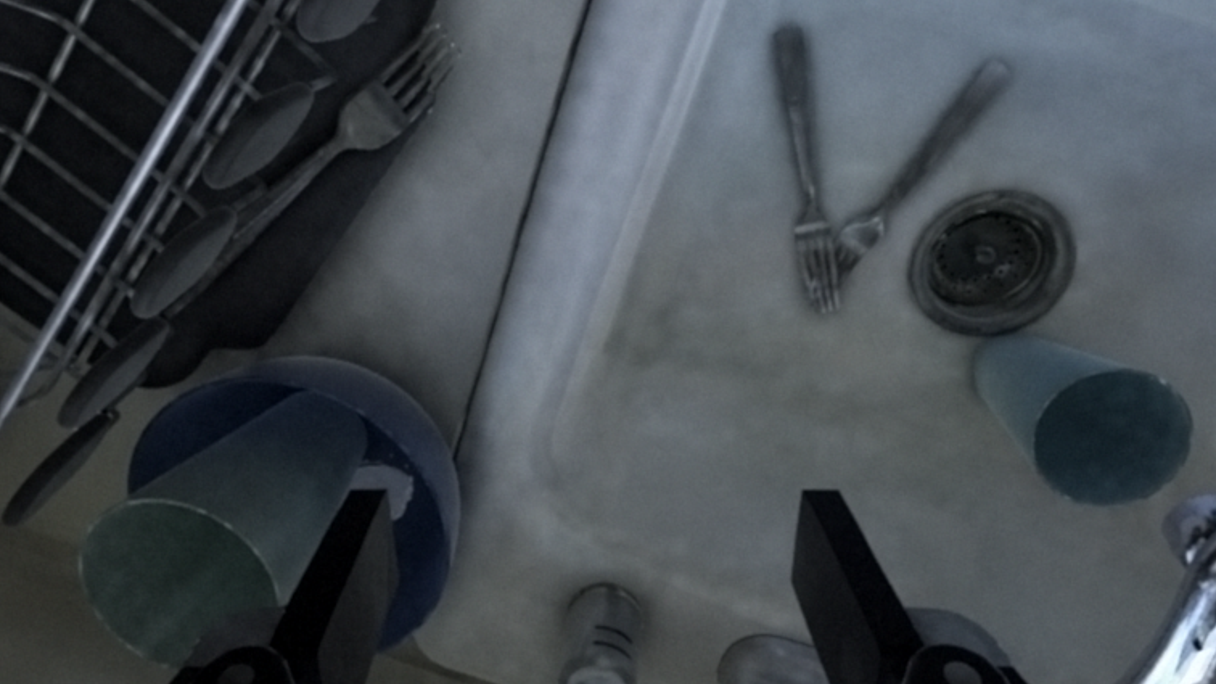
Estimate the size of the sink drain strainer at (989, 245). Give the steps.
Actual size ~ 7.4 cm
Edge pixels: (989, 207), (989, 303)
Size in the image = 303 - 207 = 96 px
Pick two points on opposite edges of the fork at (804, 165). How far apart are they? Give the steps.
Actual size ~ 19.9 cm
Edge pixels: (788, 27), (821, 307)
Size in the image = sqrt((821 - 788)**2 + (307 - 27)**2) = 282 px
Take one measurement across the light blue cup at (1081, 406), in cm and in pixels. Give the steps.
Actual size ~ 8.7 cm
Edge pixels: (1055, 492), (1097, 357)
Size in the image = sqrt((1097 - 1055)**2 + (492 - 357)**2) = 141 px
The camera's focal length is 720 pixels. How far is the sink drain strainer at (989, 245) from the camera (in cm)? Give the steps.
Depth = focal length * actual size / size in the image = 720 * 7.4 / 96 = 55.5 cm
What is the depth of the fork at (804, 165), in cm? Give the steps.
Depth = focal length * actual size / size in the image = 720 * 19.9 / 282 = 50.8 cm
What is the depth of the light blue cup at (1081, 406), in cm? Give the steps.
Depth = focal length * actual size / size in the image = 720 * 8.7 / 141 = 44.4 cm
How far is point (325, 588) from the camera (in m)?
0.106
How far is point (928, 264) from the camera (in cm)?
57.9
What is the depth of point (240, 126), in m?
0.226
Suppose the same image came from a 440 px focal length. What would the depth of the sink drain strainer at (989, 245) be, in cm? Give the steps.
Depth = focal length * actual size / size in the image = 440 * 7.4 / 96 = 33.9 cm
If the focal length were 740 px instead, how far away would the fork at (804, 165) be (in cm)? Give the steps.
Depth = focal length * actual size / size in the image = 740 * 19.9 / 282 = 52.2 cm
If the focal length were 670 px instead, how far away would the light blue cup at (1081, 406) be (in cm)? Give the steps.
Depth = focal length * actual size / size in the image = 670 * 8.7 / 141 = 41.3 cm
